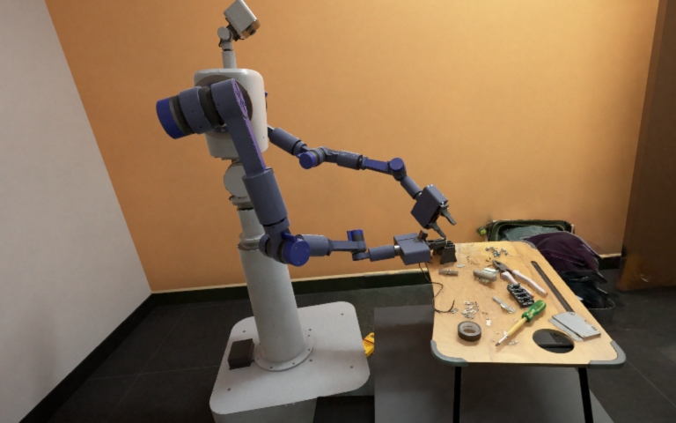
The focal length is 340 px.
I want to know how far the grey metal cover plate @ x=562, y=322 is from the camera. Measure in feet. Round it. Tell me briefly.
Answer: The depth of the grey metal cover plate @ x=562, y=322 is 3 feet.
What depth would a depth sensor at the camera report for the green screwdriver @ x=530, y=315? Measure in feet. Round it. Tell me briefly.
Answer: The green screwdriver @ x=530, y=315 lies at roughly 3 feet from the camera.
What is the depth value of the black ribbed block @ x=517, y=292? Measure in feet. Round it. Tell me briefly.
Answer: The z-distance from the camera to the black ribbed block @ x=517, y=292 is 3 feet.
